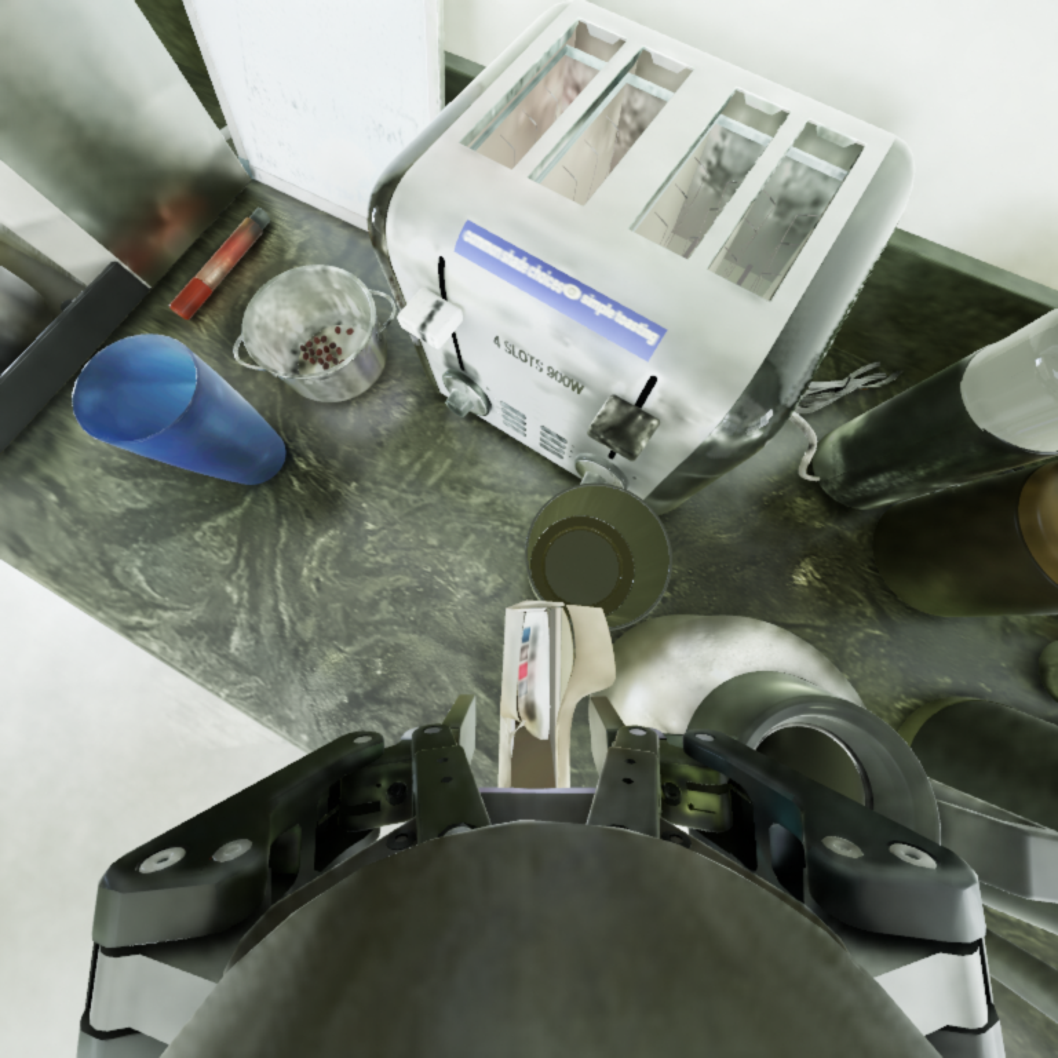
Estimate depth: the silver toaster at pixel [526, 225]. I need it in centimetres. 20.5 centimetres
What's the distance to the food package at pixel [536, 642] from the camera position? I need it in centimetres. 16.7 centimetres
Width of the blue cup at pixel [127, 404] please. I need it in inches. 3.2 inches
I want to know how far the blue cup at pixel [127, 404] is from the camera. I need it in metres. 0.289 metres
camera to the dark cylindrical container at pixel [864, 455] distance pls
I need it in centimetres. 31.8 centimetres
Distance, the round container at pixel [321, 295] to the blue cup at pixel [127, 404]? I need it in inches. 7.7 inches
